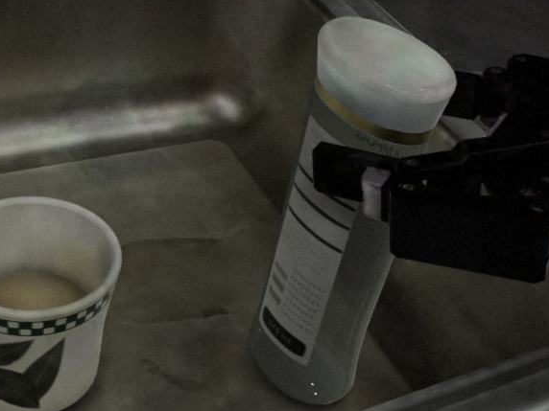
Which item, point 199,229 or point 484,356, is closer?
point 484,356

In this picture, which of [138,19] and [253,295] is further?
[138,19]

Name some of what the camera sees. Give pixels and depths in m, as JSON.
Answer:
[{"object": "white cup", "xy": [2, 274], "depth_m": 0.493}]

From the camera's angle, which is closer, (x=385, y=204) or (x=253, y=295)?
(x=385, y=204)

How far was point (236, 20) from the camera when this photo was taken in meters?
0.66

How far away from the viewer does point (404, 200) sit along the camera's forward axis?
0.33 metres

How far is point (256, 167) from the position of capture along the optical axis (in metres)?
0.67

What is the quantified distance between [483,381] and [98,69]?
38.1 cm

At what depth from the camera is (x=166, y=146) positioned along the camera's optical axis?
0.67 meters

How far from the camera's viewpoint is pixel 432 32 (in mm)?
610

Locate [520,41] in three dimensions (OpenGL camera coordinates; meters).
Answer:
(0.168, 0.112, -0.623)

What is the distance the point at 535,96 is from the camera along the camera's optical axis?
1.276 feet

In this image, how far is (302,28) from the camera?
2.066ft

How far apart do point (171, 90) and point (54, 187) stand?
0.398 feet

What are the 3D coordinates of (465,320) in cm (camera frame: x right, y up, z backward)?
(11.2, -6.8, -53.4)

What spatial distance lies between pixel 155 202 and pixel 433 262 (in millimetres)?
319

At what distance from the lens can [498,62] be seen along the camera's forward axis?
59.3 cm

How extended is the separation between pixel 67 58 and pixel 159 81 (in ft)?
0.25
